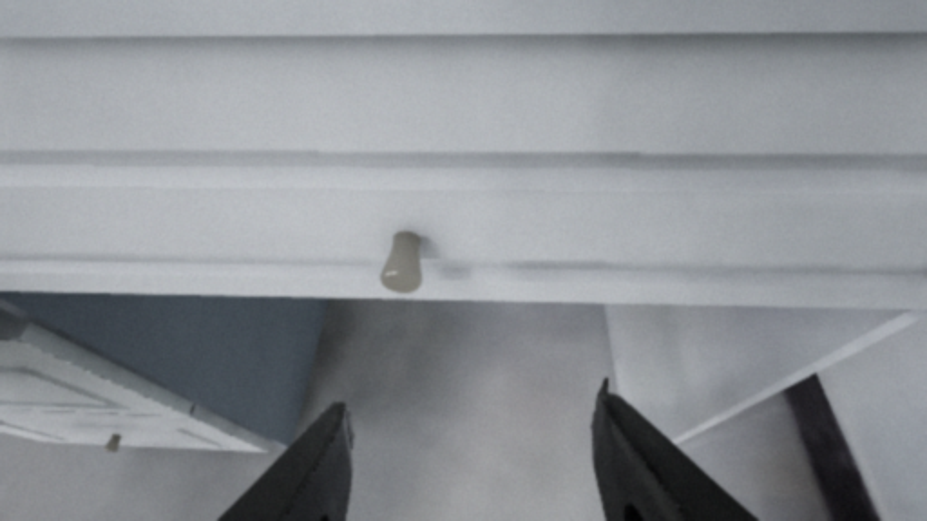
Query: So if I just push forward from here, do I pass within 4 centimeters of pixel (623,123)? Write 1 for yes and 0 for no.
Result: 0
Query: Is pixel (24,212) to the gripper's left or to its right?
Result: Left
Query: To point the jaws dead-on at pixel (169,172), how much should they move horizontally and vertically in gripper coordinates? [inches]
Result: 4.7 inches to the left; 0.8 inches up
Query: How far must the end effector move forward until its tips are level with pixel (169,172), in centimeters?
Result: 10.3 centimeters
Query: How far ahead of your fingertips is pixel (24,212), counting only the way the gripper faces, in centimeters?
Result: 11.2 centimeters
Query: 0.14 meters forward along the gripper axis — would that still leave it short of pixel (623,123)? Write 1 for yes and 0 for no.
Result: 0
